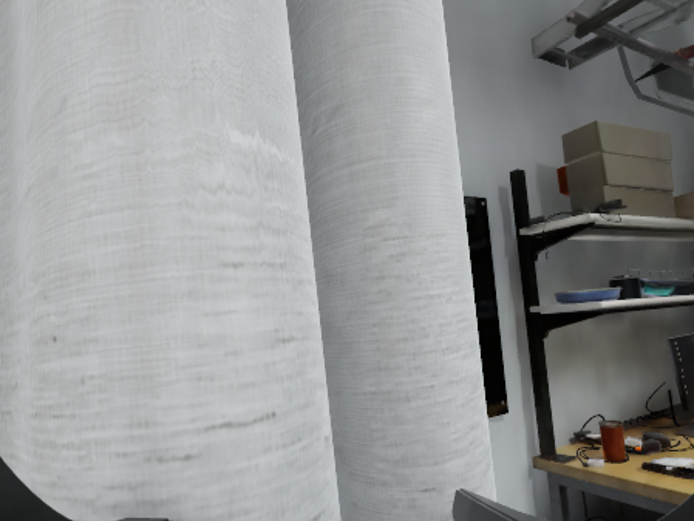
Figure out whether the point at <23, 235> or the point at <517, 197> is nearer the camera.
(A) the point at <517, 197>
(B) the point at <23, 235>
B
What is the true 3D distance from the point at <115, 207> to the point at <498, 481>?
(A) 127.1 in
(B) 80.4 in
B
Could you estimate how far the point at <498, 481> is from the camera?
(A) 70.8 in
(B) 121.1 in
A
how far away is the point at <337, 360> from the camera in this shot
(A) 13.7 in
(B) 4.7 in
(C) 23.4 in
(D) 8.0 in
D
